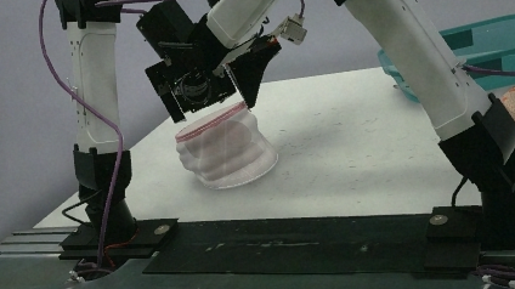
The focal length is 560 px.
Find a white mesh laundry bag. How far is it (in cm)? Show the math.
Position in the image: (228, 130)
Endpoints: (185, 169), (261, 132)
Size in pixels = sqrt((261 - 185)^2 + (169 - 132)^2) = 85 px
Real size: about 15.7 cm
Distance from the camera = focal length * real size / size in pixels = 560 * 15.7 / 85 = 103.4 cm
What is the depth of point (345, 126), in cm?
114.2
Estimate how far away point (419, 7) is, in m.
0.629
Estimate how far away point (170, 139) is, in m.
1.336
